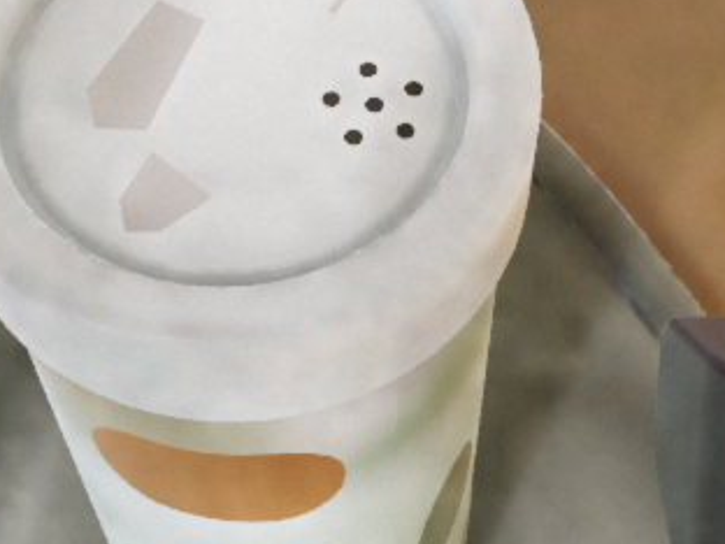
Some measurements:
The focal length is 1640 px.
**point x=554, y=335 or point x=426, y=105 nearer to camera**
point x=426, y=105

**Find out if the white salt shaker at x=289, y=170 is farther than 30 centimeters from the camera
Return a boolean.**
false

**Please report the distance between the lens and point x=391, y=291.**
9.9 centimeters

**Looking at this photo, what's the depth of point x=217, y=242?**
10.3 centimeters

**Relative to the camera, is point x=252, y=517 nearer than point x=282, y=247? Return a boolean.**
false

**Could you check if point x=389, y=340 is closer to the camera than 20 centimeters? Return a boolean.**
true

